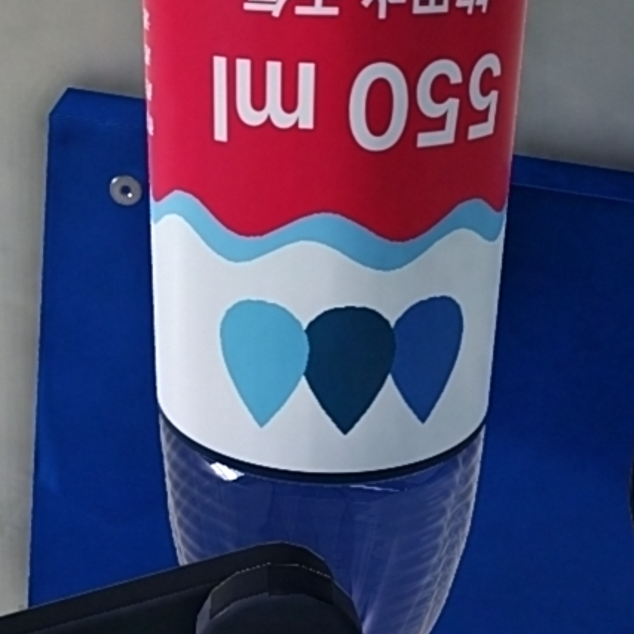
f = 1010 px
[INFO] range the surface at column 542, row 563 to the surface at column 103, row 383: 124 millimetres
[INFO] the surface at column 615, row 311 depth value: 229 millimetres
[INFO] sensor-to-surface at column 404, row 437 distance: 167 millimetres
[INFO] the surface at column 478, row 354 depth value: 173 millimetres
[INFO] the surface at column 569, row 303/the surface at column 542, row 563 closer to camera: the surface at column 569, row 303
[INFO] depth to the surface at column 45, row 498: 257 millimetres
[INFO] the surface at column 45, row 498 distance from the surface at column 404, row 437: 126 millimetres
